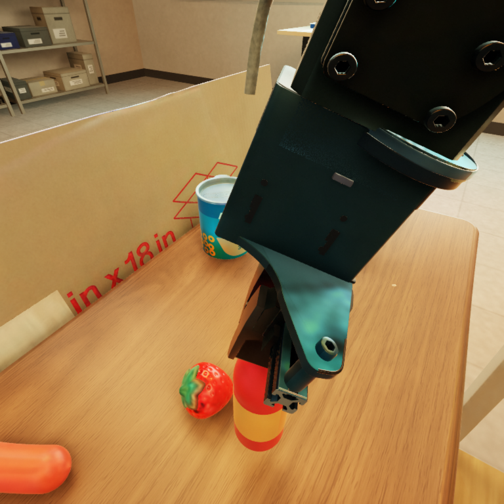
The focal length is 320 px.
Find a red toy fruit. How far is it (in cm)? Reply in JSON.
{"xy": [209, 384], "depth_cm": 22.8}
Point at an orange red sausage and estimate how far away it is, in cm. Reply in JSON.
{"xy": [32, 472], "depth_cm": 19.6}
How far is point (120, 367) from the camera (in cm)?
28.0
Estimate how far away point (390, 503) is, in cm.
20.7
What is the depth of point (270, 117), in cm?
7.8
